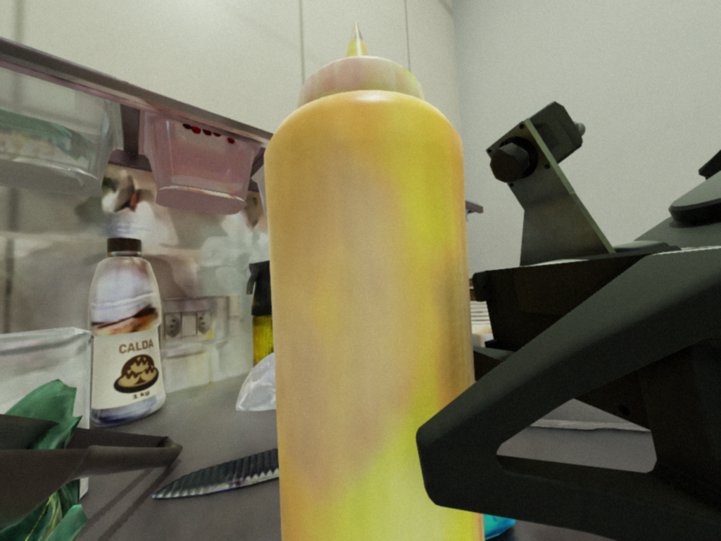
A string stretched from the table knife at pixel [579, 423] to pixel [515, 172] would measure 0.321 m.
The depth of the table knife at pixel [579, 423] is 0.288 m.
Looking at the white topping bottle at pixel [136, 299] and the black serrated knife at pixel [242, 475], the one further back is the white topping bottle.
